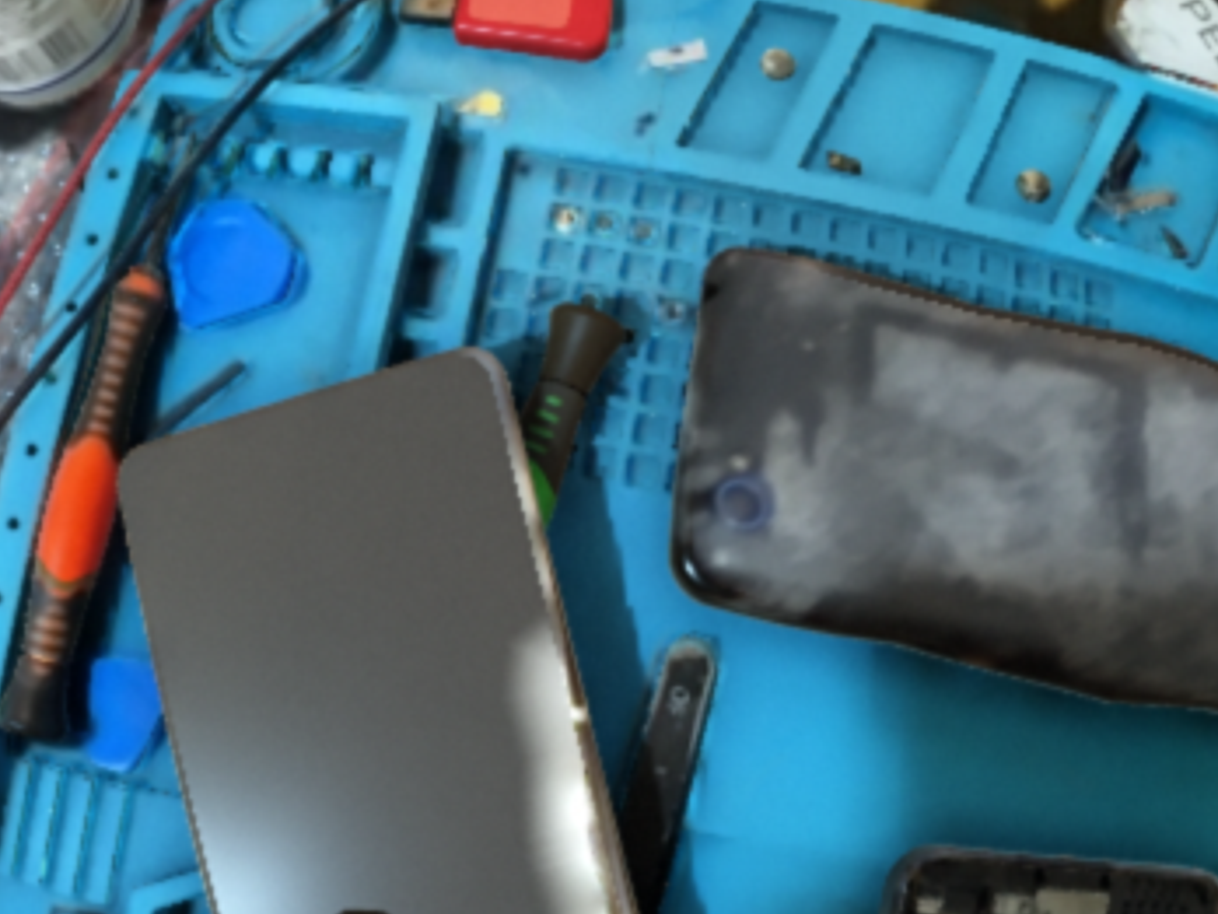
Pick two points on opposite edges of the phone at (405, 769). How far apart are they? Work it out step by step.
Actual size: about 7.3 cm
Opposite edges: (189, 822), (590, 725)
Size in pixels = sqrt((590 - 189)^2 + (822 - 725)^2) = 413 px
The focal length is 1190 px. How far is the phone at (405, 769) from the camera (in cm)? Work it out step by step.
Distance = focal length * actual size / size in pixels = 1190 * 7.3 / 413 = 21.0 cm
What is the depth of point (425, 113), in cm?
22.8
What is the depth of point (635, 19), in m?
0.23
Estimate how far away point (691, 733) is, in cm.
21.3
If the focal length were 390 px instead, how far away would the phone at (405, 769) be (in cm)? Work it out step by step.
Distance = focal length * actual size / size in pixels = 390 * 7.3 / 413 = 6.9 cm
